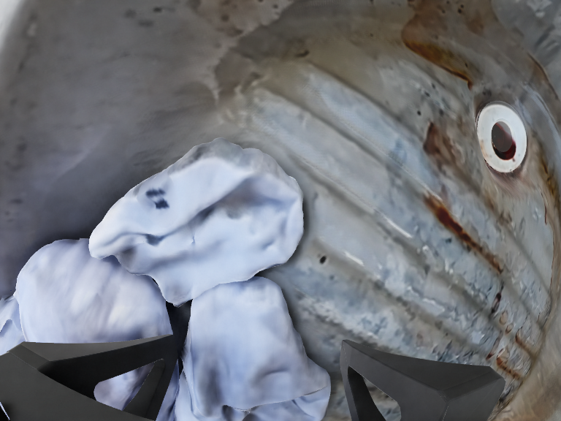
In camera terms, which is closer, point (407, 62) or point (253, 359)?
point (253, 359)

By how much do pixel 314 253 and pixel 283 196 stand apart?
3.5 cm

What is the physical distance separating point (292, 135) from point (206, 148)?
0.046 metres

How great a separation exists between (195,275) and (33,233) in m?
0.098

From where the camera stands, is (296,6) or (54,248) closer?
(54,248)

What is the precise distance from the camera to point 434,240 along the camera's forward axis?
5.12 inches

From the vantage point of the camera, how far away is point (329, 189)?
0.130 m

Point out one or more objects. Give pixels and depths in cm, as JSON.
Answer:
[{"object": "white drain ring", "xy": [510, 162], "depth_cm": 15.0}]

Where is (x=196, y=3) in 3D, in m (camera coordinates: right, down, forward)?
(-0.041, -0.102, 0.088)

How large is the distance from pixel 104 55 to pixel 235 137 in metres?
0.082

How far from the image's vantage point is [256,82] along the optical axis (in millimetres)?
134

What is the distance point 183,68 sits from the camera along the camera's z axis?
110 mm

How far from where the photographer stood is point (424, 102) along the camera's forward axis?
5.09 inches

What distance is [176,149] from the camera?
0.132 m

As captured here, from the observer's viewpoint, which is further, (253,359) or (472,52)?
(472,52)

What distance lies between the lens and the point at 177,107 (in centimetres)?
12.2

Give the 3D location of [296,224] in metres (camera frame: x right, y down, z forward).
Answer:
(0.008, 0.007, 0.121)

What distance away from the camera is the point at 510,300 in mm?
131
